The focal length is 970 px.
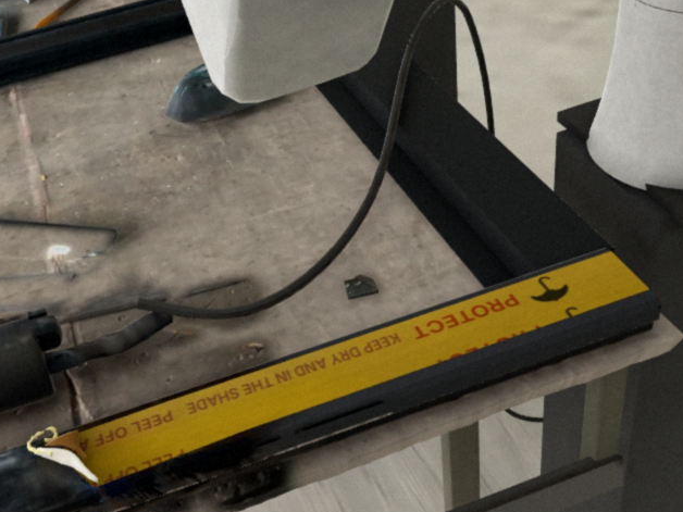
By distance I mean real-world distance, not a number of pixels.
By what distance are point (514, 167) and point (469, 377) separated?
0.710 ft

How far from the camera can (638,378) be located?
2.748 feet

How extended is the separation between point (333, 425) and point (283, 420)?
30mm

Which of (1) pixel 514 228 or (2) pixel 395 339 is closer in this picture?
(2) pixel 395 339

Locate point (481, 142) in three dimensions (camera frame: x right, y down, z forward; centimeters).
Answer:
(11.1, -9.0, 77.9)

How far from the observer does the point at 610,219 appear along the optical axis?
0.796 meters

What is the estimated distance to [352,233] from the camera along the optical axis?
70.5cm

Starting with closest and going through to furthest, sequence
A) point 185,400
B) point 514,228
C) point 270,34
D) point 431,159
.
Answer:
point 270,34
point 185,400
point 514,228
point 431,159

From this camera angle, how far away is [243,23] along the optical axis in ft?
0.568

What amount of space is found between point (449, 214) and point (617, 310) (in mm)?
176

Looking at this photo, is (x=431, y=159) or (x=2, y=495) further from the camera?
(x=431, y=159)

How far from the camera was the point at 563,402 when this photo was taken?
999 millimetres

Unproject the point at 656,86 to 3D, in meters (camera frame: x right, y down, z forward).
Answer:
(0.226, -0.122, 0.713)

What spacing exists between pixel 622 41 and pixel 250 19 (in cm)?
60.8

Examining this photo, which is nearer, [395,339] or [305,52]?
[305,52]

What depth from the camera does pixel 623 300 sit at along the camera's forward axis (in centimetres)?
62.1

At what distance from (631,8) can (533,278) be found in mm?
216

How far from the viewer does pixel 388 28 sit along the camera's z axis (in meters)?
1.252

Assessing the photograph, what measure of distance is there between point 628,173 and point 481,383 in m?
0.246

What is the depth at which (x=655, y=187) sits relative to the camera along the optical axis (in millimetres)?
745

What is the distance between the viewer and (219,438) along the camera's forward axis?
56.4 cm

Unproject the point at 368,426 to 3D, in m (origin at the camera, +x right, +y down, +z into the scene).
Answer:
(0.016, 0.105, 0.593)

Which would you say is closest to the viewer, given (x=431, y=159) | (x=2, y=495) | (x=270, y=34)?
(x=270, y=34)
